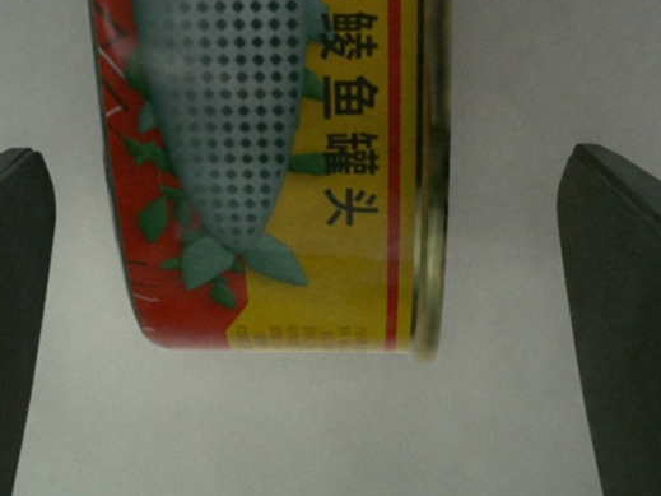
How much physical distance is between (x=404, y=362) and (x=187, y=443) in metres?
0.047

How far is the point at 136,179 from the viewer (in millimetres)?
136

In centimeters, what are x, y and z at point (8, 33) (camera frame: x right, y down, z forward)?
(-5.7, -3.8, 19.5)

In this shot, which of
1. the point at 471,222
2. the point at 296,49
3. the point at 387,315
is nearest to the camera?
the point at 296,49

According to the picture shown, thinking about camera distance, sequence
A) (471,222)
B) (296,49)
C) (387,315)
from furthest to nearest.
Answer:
1. (471,222)
2. (387,315)
3. (296,49)

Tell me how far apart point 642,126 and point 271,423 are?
0.093m

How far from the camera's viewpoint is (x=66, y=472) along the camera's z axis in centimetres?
22.3

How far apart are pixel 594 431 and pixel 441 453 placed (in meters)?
0.090

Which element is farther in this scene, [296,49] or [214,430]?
[214,430]

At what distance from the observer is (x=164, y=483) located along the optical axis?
0.737ft

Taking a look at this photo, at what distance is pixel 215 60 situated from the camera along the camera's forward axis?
0.422 ft

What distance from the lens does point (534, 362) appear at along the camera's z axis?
0.721ft

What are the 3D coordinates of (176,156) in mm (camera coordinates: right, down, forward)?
(-19, -11, 134)

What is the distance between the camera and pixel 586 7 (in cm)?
19.8

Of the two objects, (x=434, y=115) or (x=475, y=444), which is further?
(x=475, y=444)

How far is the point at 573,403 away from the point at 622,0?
0.264 ft

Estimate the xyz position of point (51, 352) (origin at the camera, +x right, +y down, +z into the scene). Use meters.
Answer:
(-0.055, 0.020, 0.215)

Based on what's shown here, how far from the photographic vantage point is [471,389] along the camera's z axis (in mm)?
221

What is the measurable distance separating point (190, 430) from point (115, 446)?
0.051ft

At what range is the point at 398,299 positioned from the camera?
0.479ft

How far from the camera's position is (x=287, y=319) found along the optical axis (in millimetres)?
150

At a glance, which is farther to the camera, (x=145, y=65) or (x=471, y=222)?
(x=471, y=222)

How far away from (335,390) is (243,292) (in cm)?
7.8
